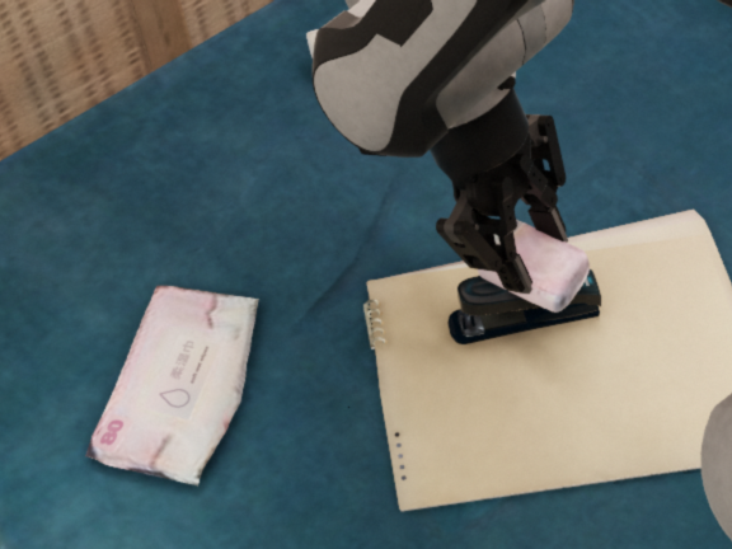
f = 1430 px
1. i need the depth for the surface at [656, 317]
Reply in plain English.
1173 millimetres from the camera.
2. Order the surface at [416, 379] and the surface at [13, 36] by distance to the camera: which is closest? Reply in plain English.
The surface at [416, 379] is in front.
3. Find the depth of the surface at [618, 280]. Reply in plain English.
That's 1197 millimetres.
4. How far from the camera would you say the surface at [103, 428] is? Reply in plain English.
Maybe 1145 millimetres.
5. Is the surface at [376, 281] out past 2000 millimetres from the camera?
no
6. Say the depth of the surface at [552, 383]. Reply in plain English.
Its depth is about 1147 millimetres.
